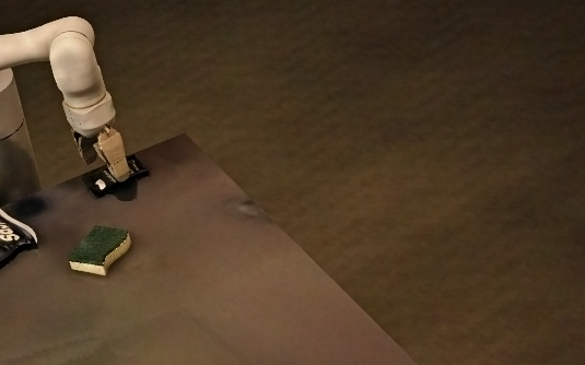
**Question:** What's the z-distance of the spot at pixel 262,244 from the camera? A rough figure will do.
**Answer:** About 14 feet from the camera.

**Question:** Depth of the spot at pixel 107,154 from the viewer? A rough figure will do.
**Answer:** It's about 14 feet away.

**Question:** What's the distance from my viewpoint to the spot at pixel 152,309? A rough figure will do.
**Answer:** Estimated at 14 feet.

**Question:** Let me check the distance from the spot at pixel 60,280 to the spot at pixel 165,351. A rough figure will do.
**Answer:** About 1 foot apart.

**Question:** how far away is the spot at pixel 126,363 from the camera in this shot
A rough figure will do.
**Answer:** It's about 13 feet away.

**Question:** i need the depth for the spot at pixel 300,331
A rough figure will do.
**Answer:** 14 feet, roughly.

**Question:** The spot at pixel 165,351 is how far from the camera? A rough figure will do.
**Answer:** 14 feet, roughly.

